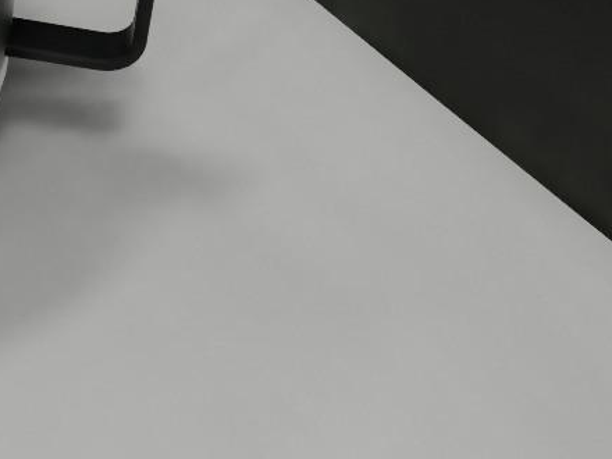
Determine the distance from the point at (594, 163) to the point at (561, 75). I need it in centimetres. Roughly is fine. Format: JSON
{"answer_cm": 3}
Which is closer: the point at (594, 384), the point at (89, 374)? Format: JSON
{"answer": "point at (89, 374)"}
Distance from the point at (89, 374) to the point at (611, 173) in centimetres? Roughly is fine. Format: JSON
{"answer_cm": 16}
distance from camera to the point at (594, 163) in centimetres? Roughly is fine. Format: JSON
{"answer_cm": 26}
